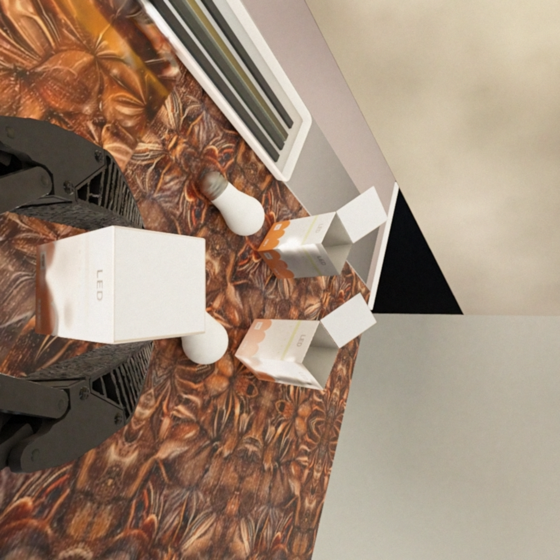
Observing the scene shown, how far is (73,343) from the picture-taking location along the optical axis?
267mm

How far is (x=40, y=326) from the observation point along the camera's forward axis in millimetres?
199

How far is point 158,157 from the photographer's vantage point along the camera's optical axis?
329 mm

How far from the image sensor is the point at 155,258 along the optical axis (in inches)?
6.55

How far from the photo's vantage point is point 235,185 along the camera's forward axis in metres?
0.402

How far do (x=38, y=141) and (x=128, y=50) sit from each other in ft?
0.859

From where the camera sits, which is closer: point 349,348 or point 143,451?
point 143,451

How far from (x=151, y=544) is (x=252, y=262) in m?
0.277

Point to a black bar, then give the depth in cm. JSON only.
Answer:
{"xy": [246, 58], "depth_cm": 41.5}

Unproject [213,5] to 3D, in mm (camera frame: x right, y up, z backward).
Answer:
(-69, 284, -379)

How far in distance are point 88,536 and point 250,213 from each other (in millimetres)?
294

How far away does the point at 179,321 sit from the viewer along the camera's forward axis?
17.5 cm

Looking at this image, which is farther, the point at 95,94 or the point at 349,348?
the point at 349,348

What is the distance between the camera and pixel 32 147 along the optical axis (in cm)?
10.6

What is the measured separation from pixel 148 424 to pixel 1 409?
0.241 m

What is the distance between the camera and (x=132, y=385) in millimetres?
154

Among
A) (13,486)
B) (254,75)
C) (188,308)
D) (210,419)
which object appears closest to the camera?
(188,308)

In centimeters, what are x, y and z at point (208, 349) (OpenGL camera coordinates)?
(-6.2, -6.0, -31.6)

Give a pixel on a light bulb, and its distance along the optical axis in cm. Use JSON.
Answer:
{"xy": [215, 188], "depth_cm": 35.0}
